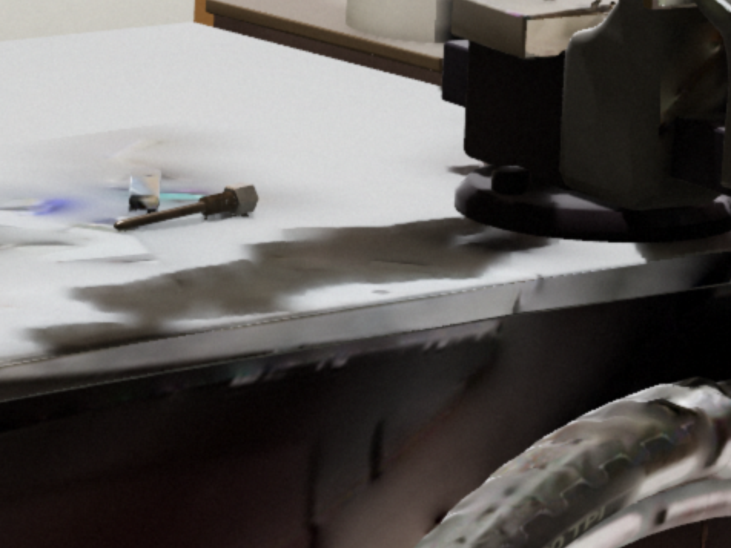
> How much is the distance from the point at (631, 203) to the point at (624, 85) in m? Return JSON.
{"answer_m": 0.06}
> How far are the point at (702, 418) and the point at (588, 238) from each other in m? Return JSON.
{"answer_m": 0.12}
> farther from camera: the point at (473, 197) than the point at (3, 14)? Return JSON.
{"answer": false}
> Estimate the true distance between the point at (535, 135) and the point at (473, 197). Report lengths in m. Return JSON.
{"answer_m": 0.05}
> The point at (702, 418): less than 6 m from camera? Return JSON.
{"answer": true}
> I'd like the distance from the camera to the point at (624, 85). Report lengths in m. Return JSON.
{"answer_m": 2.91}
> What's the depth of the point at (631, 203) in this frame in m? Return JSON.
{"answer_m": 2.92}
